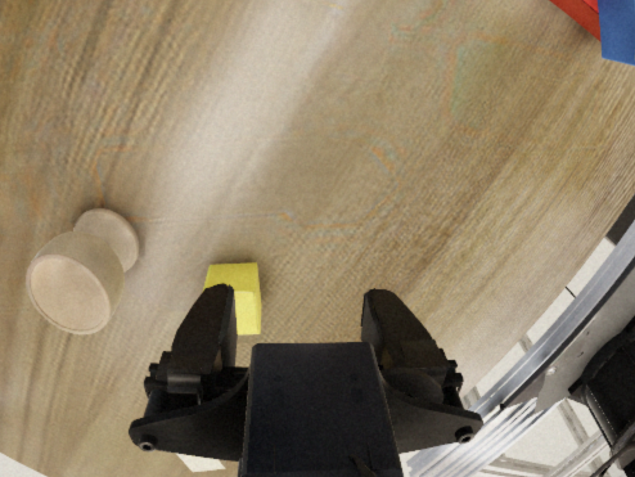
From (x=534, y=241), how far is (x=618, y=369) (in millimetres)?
139

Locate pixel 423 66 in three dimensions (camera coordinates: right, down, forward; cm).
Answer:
(5.4, -8.5, 20.2)

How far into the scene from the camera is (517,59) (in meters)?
0.202

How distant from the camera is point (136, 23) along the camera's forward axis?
7.10 inches

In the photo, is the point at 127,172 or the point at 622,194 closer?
the point at 127,172

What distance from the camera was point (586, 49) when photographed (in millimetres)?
199

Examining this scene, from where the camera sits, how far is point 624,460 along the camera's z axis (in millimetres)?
241

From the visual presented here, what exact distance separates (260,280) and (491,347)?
0.576 ft

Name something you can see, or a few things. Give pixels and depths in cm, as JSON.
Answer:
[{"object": "wooden cup", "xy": [84, 304], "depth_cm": 20.8}]

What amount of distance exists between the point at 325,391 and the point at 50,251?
15.3 cm

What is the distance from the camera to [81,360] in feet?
0.916

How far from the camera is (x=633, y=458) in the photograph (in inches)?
9.52

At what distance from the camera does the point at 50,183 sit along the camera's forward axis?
21.5cm

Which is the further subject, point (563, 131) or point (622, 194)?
point (622, 194)

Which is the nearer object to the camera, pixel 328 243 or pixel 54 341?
pixel 328 243

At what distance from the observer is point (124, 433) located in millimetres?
321

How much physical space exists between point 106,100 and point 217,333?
14.1 cm

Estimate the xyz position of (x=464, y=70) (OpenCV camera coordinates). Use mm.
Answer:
(77, -85, 203)
